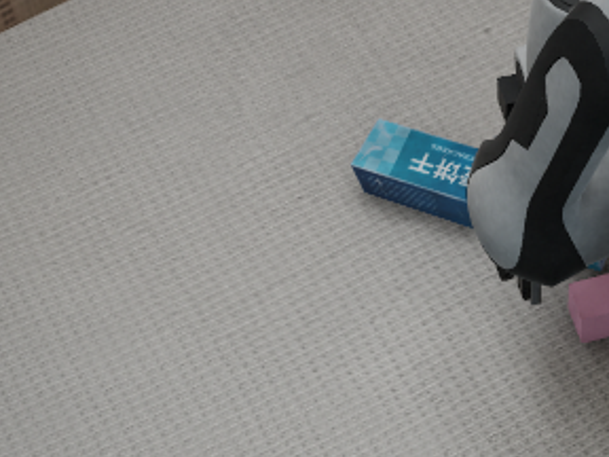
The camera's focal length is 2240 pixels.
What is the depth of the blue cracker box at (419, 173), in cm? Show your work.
Physical span ~ 6.1 cm
Opposite edges: (408, 207), (432, 135)
Span in the image = sqrt((432 - 408)**2 + (207 - 135)**2) = 76 px
Distance from the camera = focal length * physical span / span in the image = 2240 * 6.1 / 76 = 179.8 cm
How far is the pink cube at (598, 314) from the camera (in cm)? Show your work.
Physical span ~ 4.7 cm
Opposite edges: (589, 279), (604, 338)
Span in the image = sqrt((604 - 589)**2 + (338 - 279)**2) = 61 px
Distance from the camera = focal length * physical span / span in the image = 2240 * 4.7 / 61 = 172.6 cm
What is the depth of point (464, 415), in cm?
169.5
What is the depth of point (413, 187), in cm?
176.9
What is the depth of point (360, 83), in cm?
188.1
